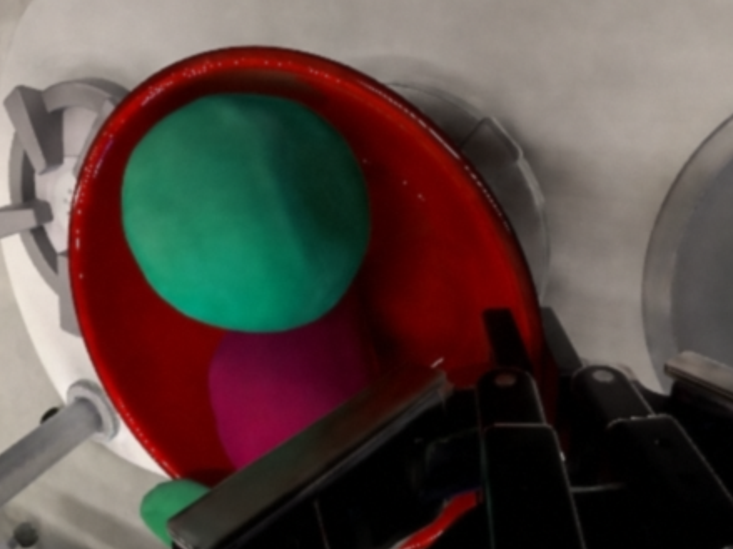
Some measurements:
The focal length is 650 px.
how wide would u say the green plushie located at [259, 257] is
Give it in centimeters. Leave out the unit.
7
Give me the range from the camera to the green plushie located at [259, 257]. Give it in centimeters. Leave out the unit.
15
